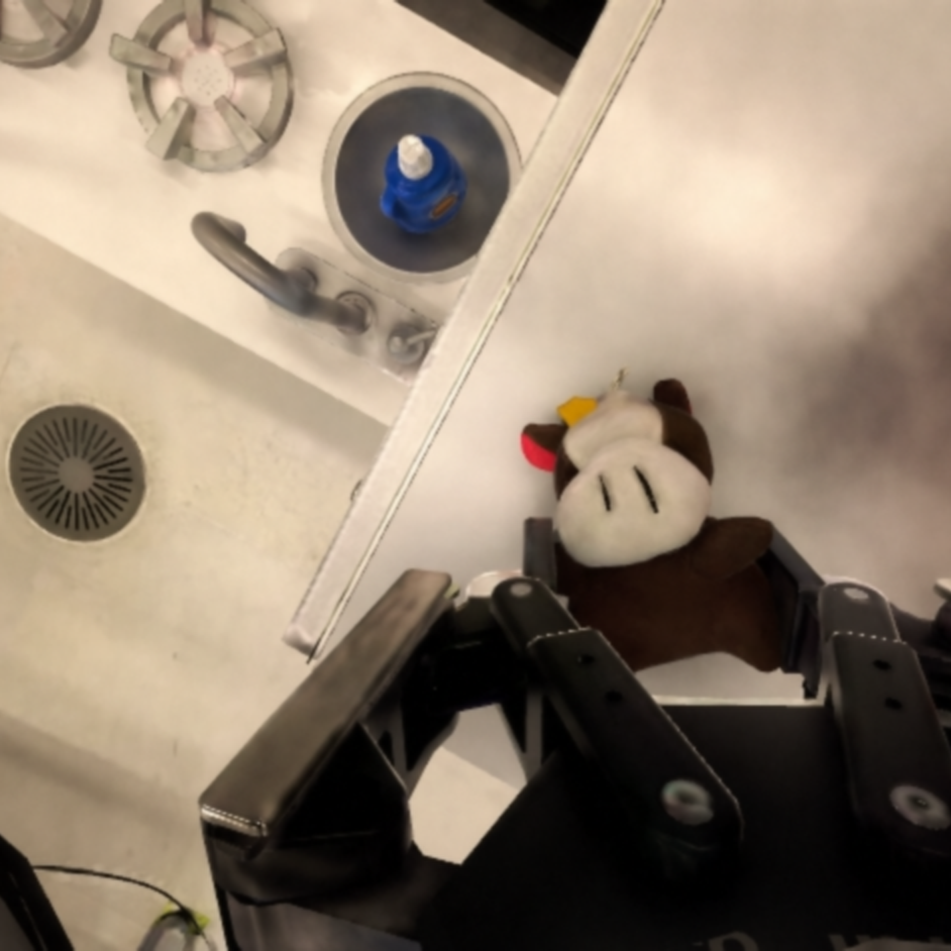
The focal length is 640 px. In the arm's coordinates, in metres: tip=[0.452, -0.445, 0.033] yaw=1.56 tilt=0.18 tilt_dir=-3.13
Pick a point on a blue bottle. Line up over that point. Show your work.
Blue bottle: at (417, 197)
Spot straight below the gripper: (638, 539)
Offset right in the image ~ -0.118 m
Offset up in the image ~ 0.178 m
Image right, in the arm's axes = (cos(yaw), sin(yaw)) = (cos(1.56), sin(1.56)) = (0.011, 1.000)
Image up, in the arm's axes = (-sin(yaw), cos(yaw)) = (-1.000, 0.011)
Move = offset right * image right + offset up * image up = -0.118 * (0.011, 1.000) + 0.178 * (-1.000, 0.011) = (-0.179, -0.116) m
Target = tip + move = (0.452, -0.445) + (-0.179, -0.116) = (0.273, -0.561) m
Distance to move = sqrt((-0.179)**2 + (-0.116)**2) = 0.213 m
Already lined up (within 0.02 m)? 0.213 >= 0.02, so no
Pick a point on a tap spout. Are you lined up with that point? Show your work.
Tap spout: at (254, 274)
Spot straight below the gripper: (638, 539)
Offset right in the image ~ -0.194 m
Offset up in the image ~ 0.102 m
Image right, in the arm's axes = (cos(yaw), sin(yaw)) = (cos(1.56), sin(1.56)) = (0.011, 1.000)
Image up, in the arm's axes = (-sin(yaw), cos(yaw)) = (-1.000, 0.011)
Move = offset right * image right + offset up * image up = -0.194 * (0.011, 1.000) + 0.102 * (-1.000, 0.011) = (-0.104, -0.193) m
Target = tip + move = (0.452, -0.445) + (-0.104, -0.193) = (0.348, -0.638) m
Distance to move = sqrt((-0.104)**2 + (-0.193)**2) = 0.219 m
Lined up (within 0.02 m)? 0.219 >= 0.02, so no
